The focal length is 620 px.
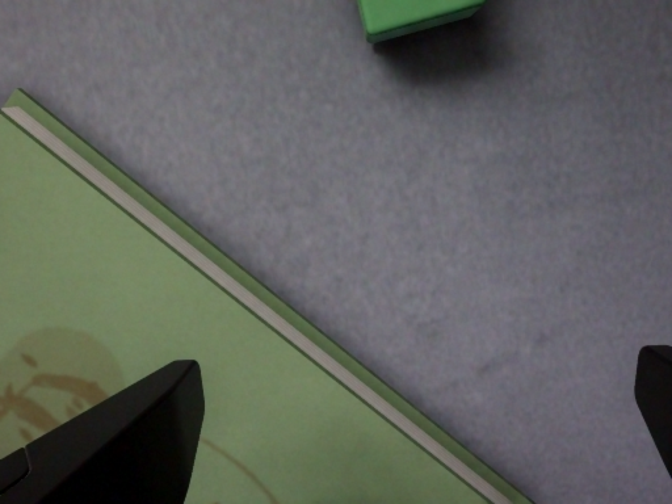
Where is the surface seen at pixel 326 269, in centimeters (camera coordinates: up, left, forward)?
(-0.5, 0.3, 17.0)

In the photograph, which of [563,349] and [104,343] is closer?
[104,343]

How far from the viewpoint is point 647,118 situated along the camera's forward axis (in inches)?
6.23

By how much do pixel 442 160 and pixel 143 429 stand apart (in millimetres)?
107

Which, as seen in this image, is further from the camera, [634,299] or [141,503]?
[634,299]

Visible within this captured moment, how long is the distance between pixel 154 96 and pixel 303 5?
0.045 meters

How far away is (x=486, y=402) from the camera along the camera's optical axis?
6.98 inches

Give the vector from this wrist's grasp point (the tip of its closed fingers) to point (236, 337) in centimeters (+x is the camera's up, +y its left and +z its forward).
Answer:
(0.2, 3.7, 3.9)

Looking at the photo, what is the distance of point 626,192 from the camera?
0.533ft

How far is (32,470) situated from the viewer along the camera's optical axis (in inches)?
2.72

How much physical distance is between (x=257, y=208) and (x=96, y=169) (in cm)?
4.3

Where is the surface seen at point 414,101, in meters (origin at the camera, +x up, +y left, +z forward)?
(0.038, -0.020, 0.159)

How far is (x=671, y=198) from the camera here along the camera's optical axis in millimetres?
162

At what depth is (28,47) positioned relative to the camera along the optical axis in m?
0.160

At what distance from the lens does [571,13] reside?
15.3cm

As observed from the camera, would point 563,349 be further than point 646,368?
Yes

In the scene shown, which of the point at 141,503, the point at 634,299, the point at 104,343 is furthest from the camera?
the point at 634,299

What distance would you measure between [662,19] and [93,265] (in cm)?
14.9

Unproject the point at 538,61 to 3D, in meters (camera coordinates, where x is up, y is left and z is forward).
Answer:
(0.048, -0.051, 0.156)

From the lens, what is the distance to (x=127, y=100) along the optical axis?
0.162 meters

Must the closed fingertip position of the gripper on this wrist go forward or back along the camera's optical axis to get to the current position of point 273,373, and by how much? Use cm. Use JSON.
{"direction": "forward", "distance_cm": 4.1}

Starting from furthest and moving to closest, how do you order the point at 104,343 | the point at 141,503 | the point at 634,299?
the point at 634,299 > the point at 104,343 > the point at 141,503

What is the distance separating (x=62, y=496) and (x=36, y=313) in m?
0.093

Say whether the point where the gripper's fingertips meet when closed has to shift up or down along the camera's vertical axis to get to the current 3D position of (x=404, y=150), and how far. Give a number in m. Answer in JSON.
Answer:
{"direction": "up", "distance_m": 0.049}

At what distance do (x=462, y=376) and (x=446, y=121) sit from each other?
0.071m

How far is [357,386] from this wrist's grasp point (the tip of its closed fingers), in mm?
63

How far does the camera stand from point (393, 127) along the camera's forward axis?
6.34 inches
